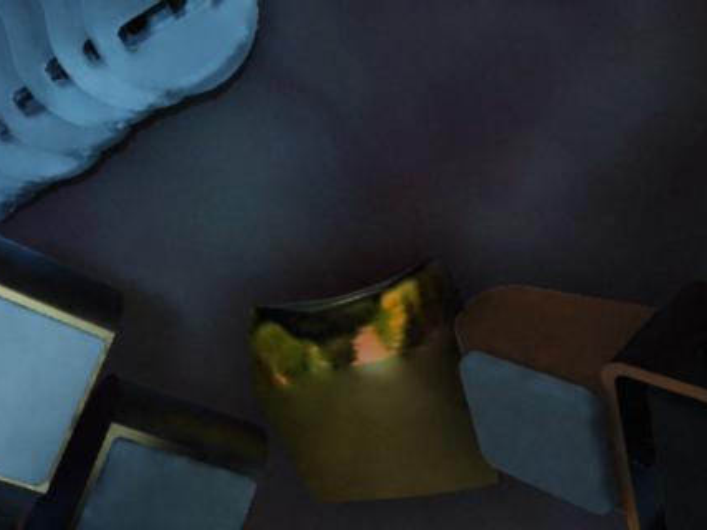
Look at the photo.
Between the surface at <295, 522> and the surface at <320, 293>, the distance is 63mm.
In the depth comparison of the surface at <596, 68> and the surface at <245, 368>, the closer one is the surface at <596, 68>.
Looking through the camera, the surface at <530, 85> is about 157mm away.
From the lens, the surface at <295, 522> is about 215mm away.
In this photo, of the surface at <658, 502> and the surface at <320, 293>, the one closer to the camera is the surface at <658, 502>.
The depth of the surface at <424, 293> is 144mm.
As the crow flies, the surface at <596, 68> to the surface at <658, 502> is 71mm.
